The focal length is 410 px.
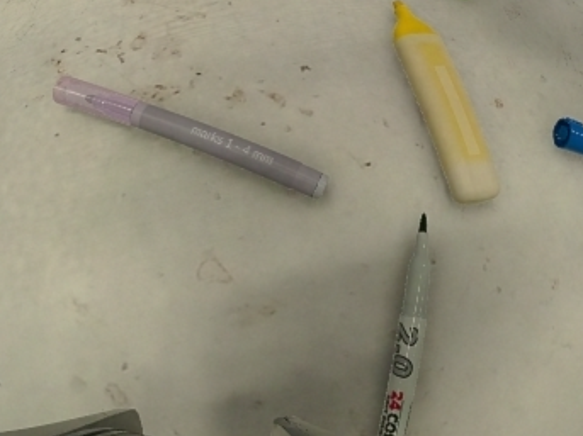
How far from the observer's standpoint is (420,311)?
0.14 meters

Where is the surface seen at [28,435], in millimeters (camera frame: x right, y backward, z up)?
(-35, -41, -28)

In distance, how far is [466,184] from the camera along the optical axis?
15.2cm

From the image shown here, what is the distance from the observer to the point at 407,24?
0.562 feet

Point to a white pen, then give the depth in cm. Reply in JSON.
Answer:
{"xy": [408, 345], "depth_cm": 13.7}

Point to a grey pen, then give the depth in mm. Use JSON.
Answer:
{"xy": [230, 151], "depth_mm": 149}

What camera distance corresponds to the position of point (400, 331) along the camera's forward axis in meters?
0.14

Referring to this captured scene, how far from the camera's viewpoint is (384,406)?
5.32 inches

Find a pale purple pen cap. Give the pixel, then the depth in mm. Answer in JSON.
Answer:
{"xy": [116, 102], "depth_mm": 148}

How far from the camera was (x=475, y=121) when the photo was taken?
0.524 ft

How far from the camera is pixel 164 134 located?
0.496ft

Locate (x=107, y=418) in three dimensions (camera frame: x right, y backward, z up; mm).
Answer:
(-34, -64, -37)

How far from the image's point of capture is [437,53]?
0.17 meters

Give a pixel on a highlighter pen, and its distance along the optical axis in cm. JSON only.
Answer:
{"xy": [475, 189], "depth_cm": 15.1}
